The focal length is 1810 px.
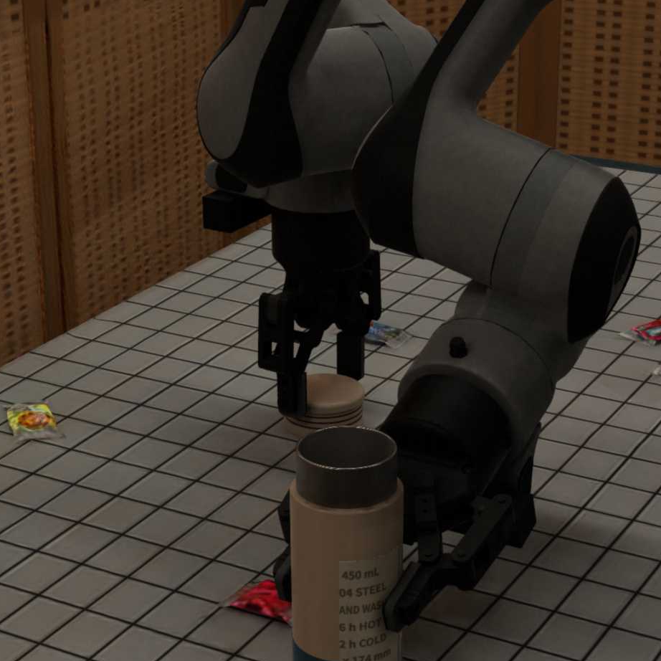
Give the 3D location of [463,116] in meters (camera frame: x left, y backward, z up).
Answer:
(-0.083, -1.131, 0.134)

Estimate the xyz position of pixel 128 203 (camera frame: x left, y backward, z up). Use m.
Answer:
(0.242, -2.167, 0.152)

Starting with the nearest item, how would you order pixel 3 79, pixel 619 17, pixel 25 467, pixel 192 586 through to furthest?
1. pixel 192 586
2. pixel 25 467
3. pixel 3 79
4. pixel 619 17

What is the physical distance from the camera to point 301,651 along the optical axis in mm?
1035

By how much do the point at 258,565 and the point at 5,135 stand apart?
0.830m

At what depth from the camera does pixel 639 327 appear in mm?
1600

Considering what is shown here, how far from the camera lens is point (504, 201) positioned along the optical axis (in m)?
1.100

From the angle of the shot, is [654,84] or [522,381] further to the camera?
[654,84]

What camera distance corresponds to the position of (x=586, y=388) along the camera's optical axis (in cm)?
149.3

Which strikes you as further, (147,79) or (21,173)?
(147,79)

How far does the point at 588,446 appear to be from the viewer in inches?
54.67

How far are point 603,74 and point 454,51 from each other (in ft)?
5.100

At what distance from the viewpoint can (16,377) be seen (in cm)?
152.3

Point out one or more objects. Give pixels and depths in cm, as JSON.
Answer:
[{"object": "yellow wrapped candy", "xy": [29, 428], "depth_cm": 141.6}, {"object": "beige canister", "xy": [355, 490], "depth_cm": 98.6}, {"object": "blue wrapped candy", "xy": [396, 338], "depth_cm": 158.9}]

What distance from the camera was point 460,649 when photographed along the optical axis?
3.676ft

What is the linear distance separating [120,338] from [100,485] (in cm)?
28.9

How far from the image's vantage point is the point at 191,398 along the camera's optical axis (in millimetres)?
1479

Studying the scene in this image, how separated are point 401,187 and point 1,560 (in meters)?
0.380
